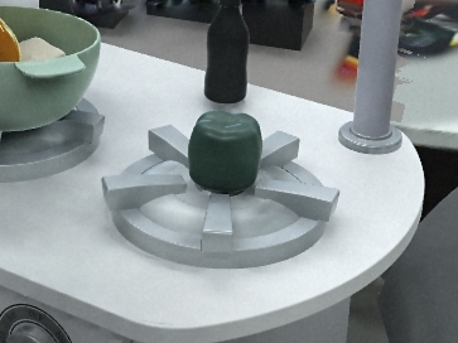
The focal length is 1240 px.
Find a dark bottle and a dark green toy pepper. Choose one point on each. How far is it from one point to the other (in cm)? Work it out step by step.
Dark bottle: at (223, 44), depth ≈ 86.8 cm
Dark green toy pepper: at (225, 149), depth ≈ 71.2 cm
Difference across the image ≈ 6.0 cm
Depth difference = 86.8 − 71.2 = 15.6 cm
Distance = √(difference across the image² + depth difference²) = √(6.0² + 15.6²) = 16.7 cm
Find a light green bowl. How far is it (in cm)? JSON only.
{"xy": [42, 92], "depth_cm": 74.3}
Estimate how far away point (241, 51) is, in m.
0.873
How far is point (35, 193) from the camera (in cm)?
75.5
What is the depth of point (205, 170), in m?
0.718
